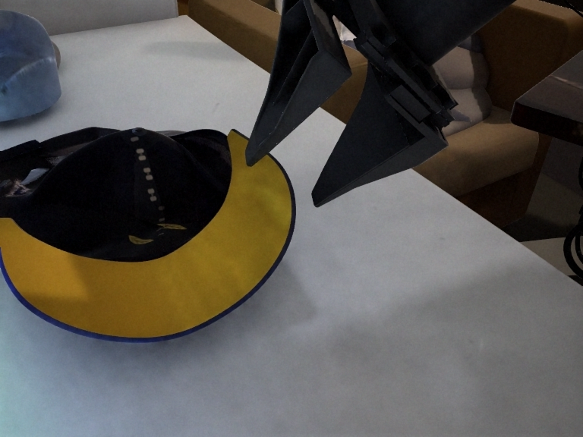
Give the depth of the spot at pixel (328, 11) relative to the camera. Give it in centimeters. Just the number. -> 28.5
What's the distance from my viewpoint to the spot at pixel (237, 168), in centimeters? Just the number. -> 36.0
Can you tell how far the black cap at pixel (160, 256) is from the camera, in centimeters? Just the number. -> 32.9
